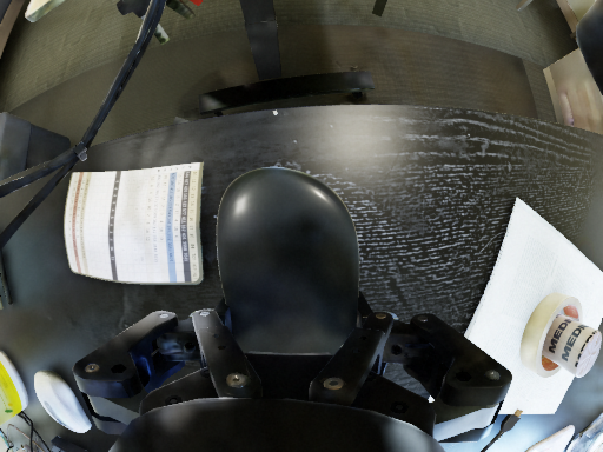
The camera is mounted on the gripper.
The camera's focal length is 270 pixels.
Please report the distance between the lens and the black cable near (x=505, y=423).
Options: 8 inches | 5 inches
8 inches
Looking at this photo, is the tape roll near (x=527, y=349) farther from the camera than the surface at (x=213, y=323)?
Options: Yes | No
Yes
Would you say the surface at (x=58, y=396) sits under 20 inches away from the camera?
Options: Yes | No
Yes
Can you measure the tape roll near (x=527, y=349) to the white computer mouse near (x=51, y=392)?
Options: 33 inches | 21 inches
21 inches
Give me the depth of the white computer mouse near (x=51, y=392).
Options: 13 inches | 25 inches | 7 inches
7 inches
distance camera the surface at (x=325, y=41)
Options: 36 inches | 24 inches
36 inches
